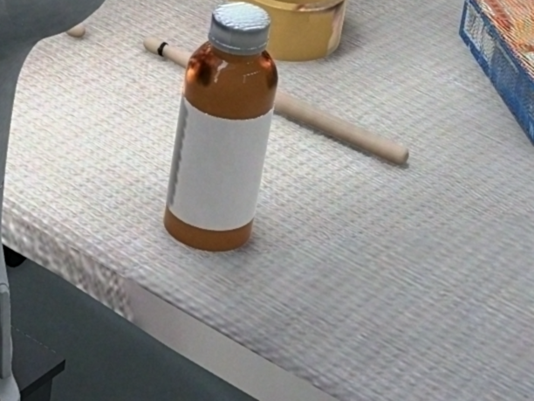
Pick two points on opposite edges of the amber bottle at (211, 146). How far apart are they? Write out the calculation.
Physical span ≈ 6.3 cm
Endpoints: (174, 140), (265, 155)
Apparent span = √((265 − 174)² + (155 − 140)²) = 92 px
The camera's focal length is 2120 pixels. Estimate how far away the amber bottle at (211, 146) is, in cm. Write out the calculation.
Depth = focal length × physical span / apparent span = 2120 × 6.3 / 92 = 145.2 cm
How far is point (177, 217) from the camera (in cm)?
147.7
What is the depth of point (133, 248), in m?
1.47
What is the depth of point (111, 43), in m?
1.72
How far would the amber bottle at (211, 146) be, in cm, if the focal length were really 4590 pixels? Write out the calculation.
Depth = focal length × physical span / apparent span = 4590 × 6.3 / 92 = 314.3 cm
